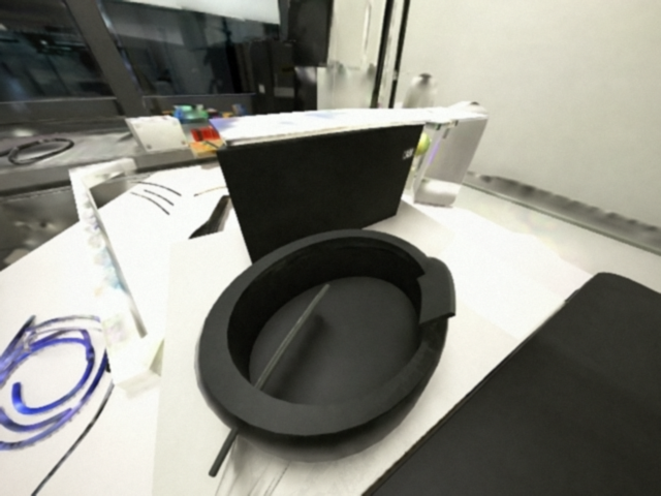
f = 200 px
* **camera depth of the surface at 333,23 (inches):** 40.7
* **distance camera to the surface at 70,365 (inches):** 10.7
* **the surface at 340,164 depth estimate (inches):** 9.2
